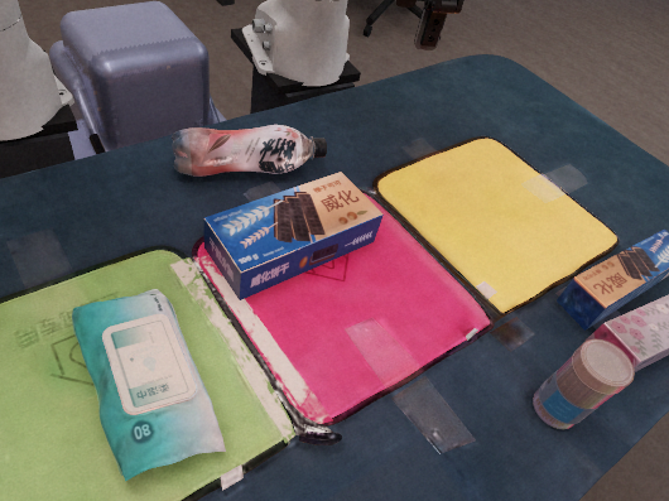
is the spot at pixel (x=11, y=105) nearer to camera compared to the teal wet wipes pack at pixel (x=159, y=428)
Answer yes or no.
no

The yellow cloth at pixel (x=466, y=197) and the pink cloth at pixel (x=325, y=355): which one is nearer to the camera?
the pink cloth

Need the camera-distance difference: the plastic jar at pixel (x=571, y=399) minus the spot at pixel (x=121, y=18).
approximately -0.405 m

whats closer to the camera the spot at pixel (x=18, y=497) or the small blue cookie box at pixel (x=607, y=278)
the spot at pixel (x=18, y=497)

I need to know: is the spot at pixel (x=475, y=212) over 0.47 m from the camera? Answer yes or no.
yes

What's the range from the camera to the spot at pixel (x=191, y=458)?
approximately 0.482 m

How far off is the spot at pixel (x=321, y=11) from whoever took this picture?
approximately 0.854 m

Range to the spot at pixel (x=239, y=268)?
approximately 0.574 m

